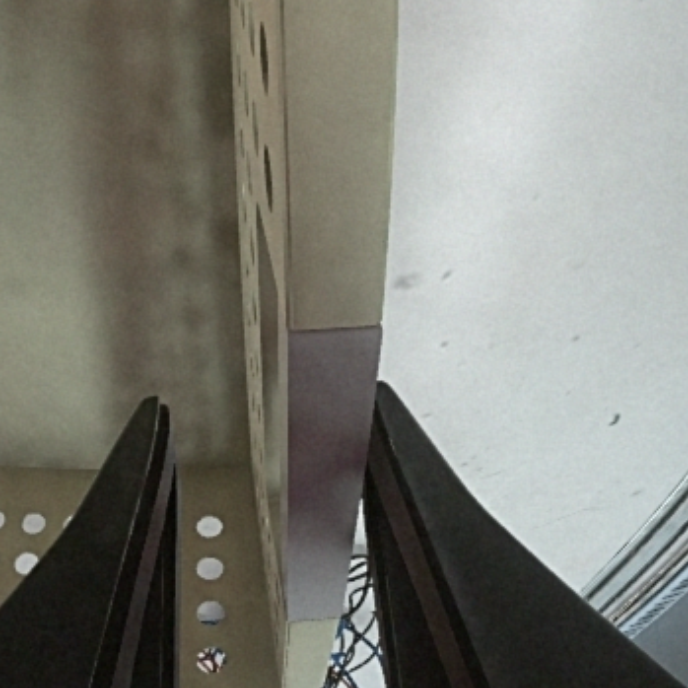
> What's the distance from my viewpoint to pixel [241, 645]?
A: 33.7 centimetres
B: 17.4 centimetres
B: 17.4 centimetres
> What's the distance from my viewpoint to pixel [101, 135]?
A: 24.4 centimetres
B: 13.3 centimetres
B: 13.3 centimetres
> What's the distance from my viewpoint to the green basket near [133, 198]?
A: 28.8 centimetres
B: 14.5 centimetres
B: 14.5 centimetres
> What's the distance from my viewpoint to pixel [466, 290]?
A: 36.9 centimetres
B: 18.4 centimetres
B: 18.4 centimetres
